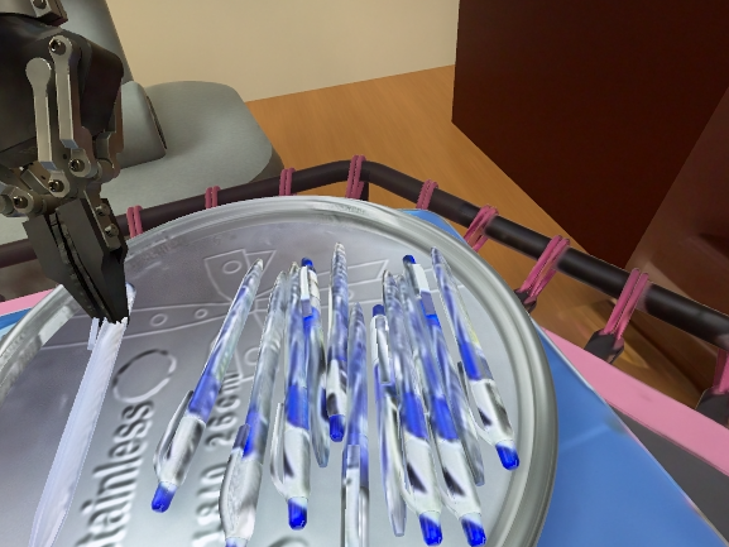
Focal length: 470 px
The segment joining the pen at (337, 368) and the point at (368, 254) has a length of 9.0 centimeters.
The scene depth at the point at (287, 345) is 21.8 centimeters.
Taking depth into account, the point at (392, 370) and the point at (30, 545) are 13.7 centimeters apart.
